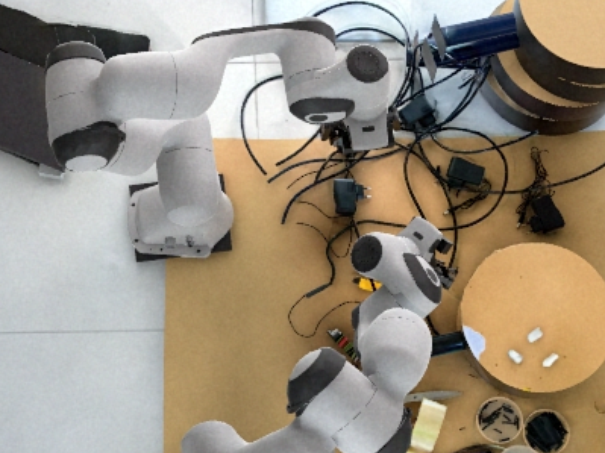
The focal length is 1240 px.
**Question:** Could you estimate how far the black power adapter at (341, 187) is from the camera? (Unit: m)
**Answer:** Around 2.62 meters.

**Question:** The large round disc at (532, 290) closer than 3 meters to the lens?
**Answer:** yes

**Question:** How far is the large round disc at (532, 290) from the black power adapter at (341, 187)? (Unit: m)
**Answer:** Estimated: 0.45 meters.

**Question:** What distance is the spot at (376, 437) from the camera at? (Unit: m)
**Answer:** I'd say 1.89 meters.

